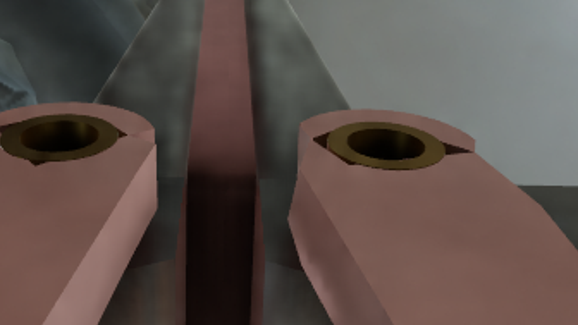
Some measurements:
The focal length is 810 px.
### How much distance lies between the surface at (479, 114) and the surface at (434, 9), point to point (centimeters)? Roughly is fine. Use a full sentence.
The surface at (479, 114) and the surface at (434, 9) sit about 3cm from each other.

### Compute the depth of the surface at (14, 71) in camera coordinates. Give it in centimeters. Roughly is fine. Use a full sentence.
The surface at (14, 71) lies at roughly 27cm from the camera.

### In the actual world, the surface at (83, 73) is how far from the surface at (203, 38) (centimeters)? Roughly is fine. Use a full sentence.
The actual distance between the surface at (83, 73) and the surface at (203, 38) is close to 23cm.

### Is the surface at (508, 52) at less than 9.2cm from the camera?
Nope.

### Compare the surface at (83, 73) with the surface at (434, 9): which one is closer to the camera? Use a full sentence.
Looking at the surface at (83, 73) and the surface at (434, 9), the camera sits closer to the surface at (434, 9).

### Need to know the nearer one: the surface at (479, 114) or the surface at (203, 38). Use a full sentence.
Of the surface at (479, 114) and the surface at (203, 38), the one in front from the camera's view is the surface at (203, 38).

